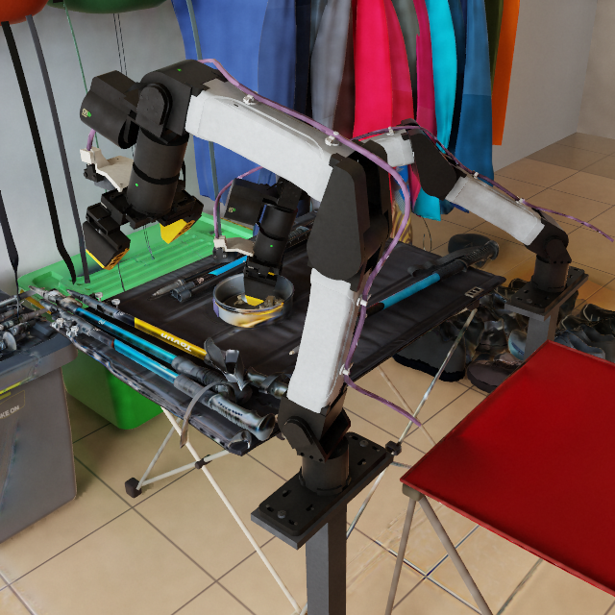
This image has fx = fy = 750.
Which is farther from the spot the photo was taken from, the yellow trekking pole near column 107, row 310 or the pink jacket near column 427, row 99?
the pink jacket
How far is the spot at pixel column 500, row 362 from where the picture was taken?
roughly 2.04 m
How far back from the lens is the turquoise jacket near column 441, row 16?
roughly 1.96 m
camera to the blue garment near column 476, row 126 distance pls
roughly 2.09 m
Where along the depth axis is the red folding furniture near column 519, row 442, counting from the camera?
roughly 1.21 m
